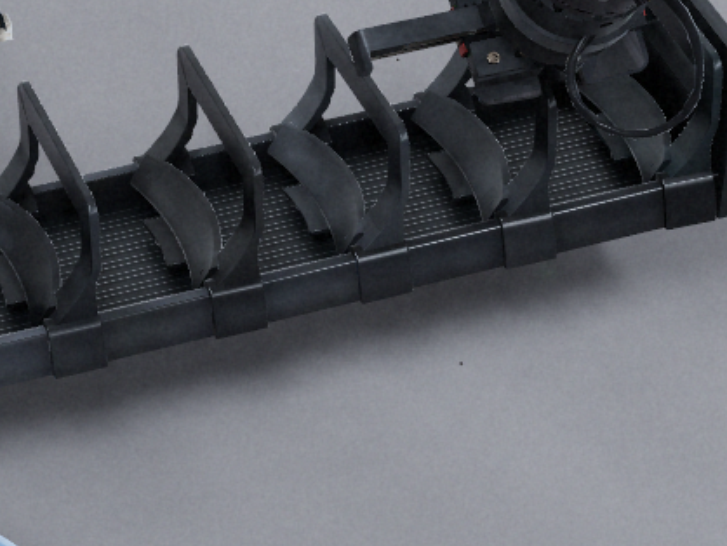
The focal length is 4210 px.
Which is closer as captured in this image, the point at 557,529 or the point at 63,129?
the point at 557,529

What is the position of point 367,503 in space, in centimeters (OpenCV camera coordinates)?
(0.2, 9.6, 175.7)

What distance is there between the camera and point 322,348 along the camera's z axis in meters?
1.84

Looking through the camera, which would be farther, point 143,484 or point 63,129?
point 63,129

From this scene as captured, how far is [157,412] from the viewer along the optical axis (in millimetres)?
1807

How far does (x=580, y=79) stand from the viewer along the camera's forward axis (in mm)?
1744

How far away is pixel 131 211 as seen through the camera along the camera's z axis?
1.83 meters

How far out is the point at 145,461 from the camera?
1781 millimetres

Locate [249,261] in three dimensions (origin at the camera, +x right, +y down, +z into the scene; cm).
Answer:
(-4.7, -0.5, 174.6)

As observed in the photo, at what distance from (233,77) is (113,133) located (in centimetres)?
7.1

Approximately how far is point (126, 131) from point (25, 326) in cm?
23.3

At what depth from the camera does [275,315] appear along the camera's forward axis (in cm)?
176.1

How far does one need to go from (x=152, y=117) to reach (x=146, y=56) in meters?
0.05

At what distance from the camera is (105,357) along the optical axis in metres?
1.74

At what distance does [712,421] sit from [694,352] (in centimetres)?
4.8

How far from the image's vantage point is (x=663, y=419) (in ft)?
5.89

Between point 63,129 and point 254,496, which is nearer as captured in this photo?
point 254,496

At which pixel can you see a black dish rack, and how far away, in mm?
(312, 197), 1812 mm
